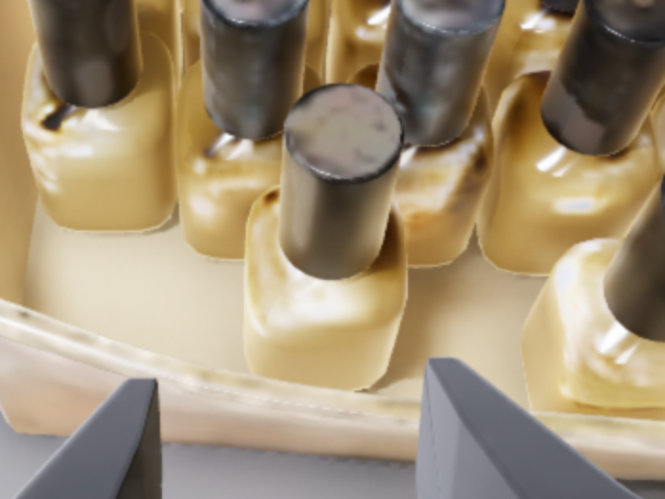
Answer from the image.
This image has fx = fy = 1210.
The range from the camera to the spot at (164, 357) is 17.5cm.
In this image, the depth of the spot at (494, 12) is roughly 16.7cm.
The distance between the lens and the spot at (317, 334) is 18.4cm.
In camera coordinates, the spot at (324, 227) has a depth of 16.4cm.
The estimated depth of the spot at (206, 178) from the camera is 19.2cm.
The distance between the camera and the spot at (189, 193) comes out to 19.7cm.
The camera sees the spot at (46, 212) at a depth of 21.4cm.
